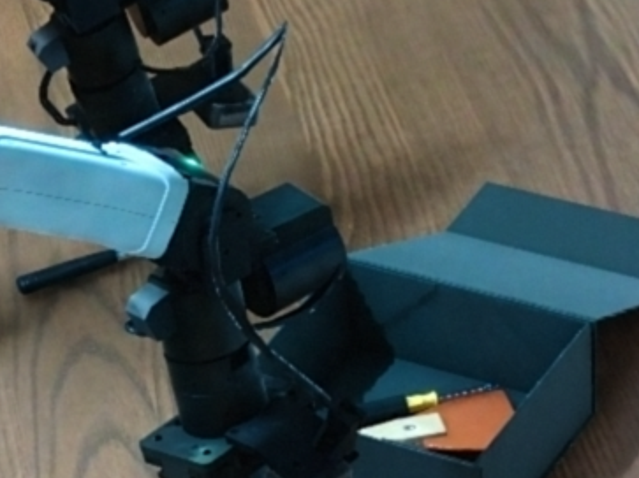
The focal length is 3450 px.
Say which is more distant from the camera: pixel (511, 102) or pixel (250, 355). pixel (511, 102)
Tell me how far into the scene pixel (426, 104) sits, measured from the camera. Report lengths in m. 2.84
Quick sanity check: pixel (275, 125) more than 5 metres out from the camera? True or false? false
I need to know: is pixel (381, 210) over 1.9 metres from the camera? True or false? true
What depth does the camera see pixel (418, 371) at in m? 2.53
